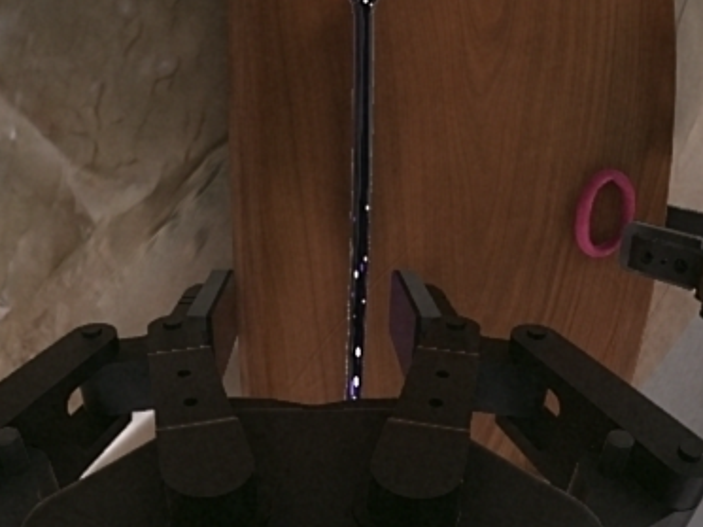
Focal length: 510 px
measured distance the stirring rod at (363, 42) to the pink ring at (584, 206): 122 mm.
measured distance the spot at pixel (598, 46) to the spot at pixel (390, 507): 211 mm.
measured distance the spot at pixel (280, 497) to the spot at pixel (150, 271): 128 mm.
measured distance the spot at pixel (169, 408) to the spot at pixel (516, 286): 168 mm.
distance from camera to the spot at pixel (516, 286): 208 mm.
